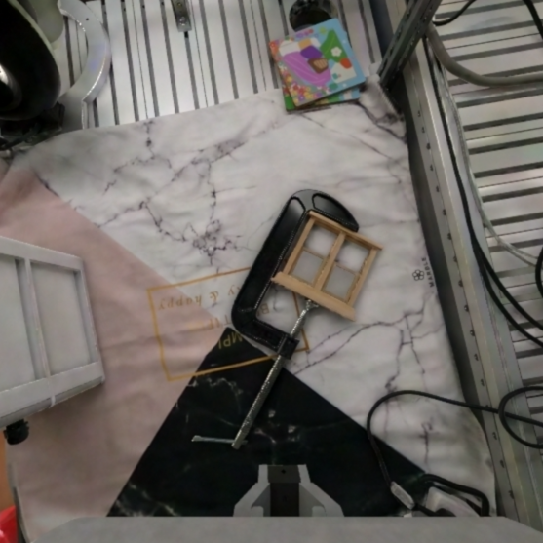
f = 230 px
vertical gripper-frame offset to the wooden window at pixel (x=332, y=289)?
Up: 14 cm.
can u tell if the power cable at pixel (x=372, y=410) is left or right of gripper
Right.
How far does the hand need to go straight ahead to be even with the power cable at pixel (x=372, y=410)?
26 cm.
